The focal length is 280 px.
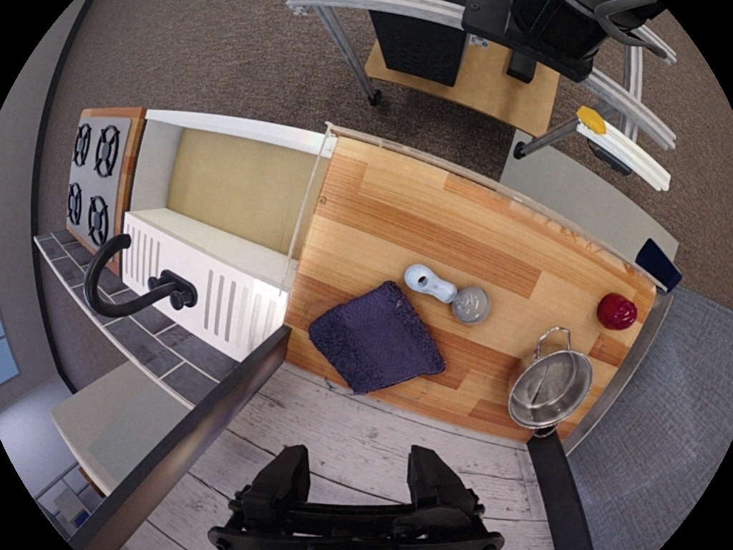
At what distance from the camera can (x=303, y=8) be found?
0.717 ft

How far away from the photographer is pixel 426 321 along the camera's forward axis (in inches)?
10.01

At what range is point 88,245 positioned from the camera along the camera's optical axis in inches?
13.93

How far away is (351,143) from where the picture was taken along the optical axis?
9.00 inches

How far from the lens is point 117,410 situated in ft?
1.89

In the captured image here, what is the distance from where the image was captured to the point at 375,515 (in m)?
0.08

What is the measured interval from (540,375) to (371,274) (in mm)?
212

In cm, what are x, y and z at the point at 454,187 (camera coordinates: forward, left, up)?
(22.1, -7.5, 7.5)

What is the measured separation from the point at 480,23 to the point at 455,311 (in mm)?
272

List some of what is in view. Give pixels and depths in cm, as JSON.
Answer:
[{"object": "purple towel", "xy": [383, 318], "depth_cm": 25.0}, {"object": "metal pot", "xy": [554, 368], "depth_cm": 23.8}, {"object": "blue handled utensil", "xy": [467, 304], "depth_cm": 22.4}]

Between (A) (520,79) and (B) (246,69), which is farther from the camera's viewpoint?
(B) (246,69)

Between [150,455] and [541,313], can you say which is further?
[541,313]

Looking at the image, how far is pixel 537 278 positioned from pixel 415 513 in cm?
22.7

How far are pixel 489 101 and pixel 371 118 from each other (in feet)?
1.12

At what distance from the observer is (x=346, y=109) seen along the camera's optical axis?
0.70 meters

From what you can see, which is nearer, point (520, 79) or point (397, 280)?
point (397, 280)

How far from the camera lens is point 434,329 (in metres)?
0.26

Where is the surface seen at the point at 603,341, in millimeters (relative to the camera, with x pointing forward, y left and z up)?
(220, -260, -73)
